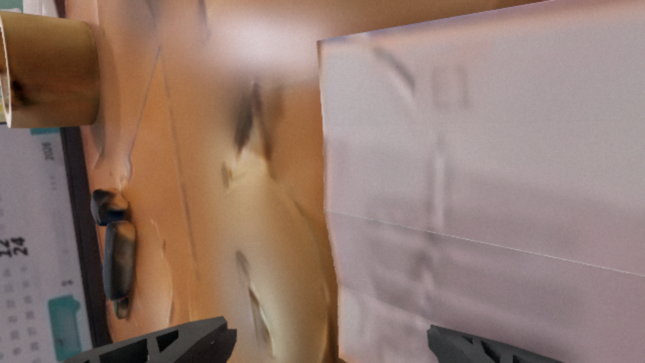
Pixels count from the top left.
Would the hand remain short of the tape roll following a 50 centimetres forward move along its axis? No.
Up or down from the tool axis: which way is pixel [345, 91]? Up.
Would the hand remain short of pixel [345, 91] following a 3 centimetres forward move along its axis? No.
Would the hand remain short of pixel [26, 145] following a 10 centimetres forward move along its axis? Yes.
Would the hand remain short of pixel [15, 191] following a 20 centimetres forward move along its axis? Yes.
